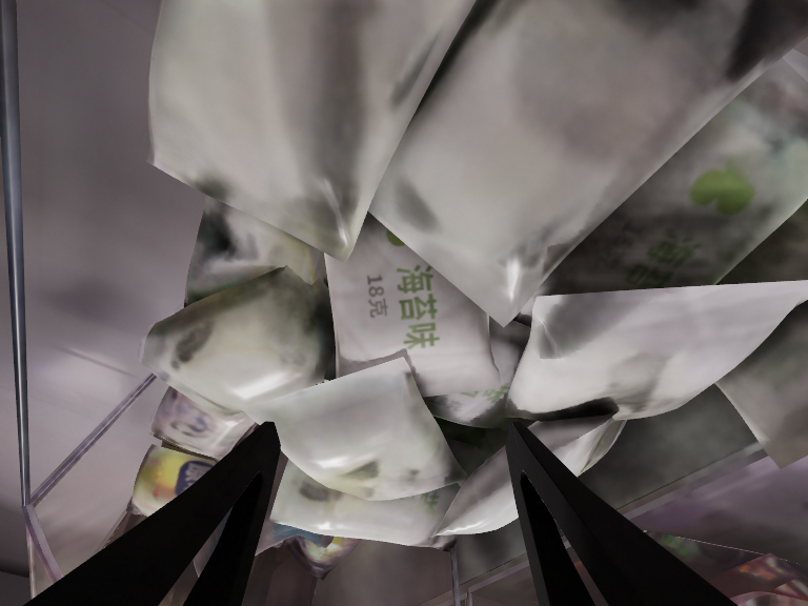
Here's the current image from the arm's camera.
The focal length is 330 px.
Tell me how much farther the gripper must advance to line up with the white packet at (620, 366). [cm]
Around 0.9 cm
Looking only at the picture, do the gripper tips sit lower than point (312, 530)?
No
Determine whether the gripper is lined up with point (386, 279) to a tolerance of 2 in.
Yes
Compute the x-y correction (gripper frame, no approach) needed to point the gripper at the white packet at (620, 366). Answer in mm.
77 mm to the right / 22 mm up
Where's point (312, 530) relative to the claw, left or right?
Left
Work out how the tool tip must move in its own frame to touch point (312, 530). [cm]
4.8 cm to the left / 10.9 cm down / 2.0 cm forward
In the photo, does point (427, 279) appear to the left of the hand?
No
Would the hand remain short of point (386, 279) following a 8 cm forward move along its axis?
No
